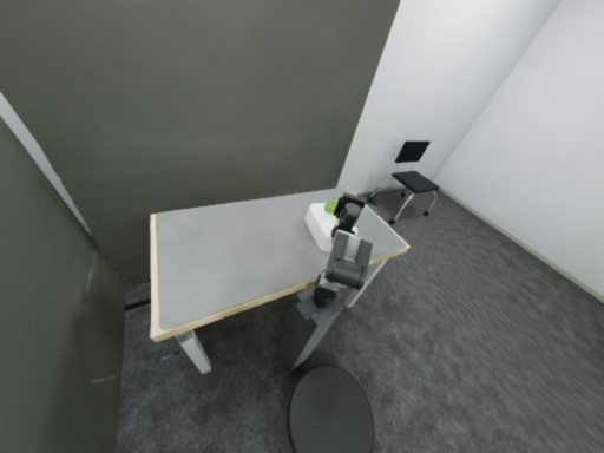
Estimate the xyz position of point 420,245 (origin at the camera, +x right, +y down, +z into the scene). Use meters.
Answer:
(1.392, 0.228, 2.373)

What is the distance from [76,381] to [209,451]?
26.82 inches

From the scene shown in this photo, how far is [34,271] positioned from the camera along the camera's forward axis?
725 mm

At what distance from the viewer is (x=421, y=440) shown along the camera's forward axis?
1152 millimetres

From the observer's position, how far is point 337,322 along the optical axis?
5.090ft

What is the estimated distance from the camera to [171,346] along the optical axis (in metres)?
1.26

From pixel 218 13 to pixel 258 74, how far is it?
9.28 inches

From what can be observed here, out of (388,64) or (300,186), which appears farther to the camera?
(388,64)

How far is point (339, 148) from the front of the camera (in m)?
1.47

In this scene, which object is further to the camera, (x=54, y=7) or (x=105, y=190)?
(x=105, y=190)

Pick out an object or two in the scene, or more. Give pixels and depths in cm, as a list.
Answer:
- office chair [408,150]: 243.0 cm

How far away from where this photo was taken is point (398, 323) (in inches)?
64.22

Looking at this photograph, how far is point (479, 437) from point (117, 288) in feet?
7.93

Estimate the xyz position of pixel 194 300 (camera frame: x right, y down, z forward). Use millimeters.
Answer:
(-386, 264, 723)

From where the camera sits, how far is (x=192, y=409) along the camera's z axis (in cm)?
107.8

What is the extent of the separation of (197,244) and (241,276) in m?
0.26

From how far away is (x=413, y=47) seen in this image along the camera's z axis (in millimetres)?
1794

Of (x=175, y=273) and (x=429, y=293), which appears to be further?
(x=429, y=293)
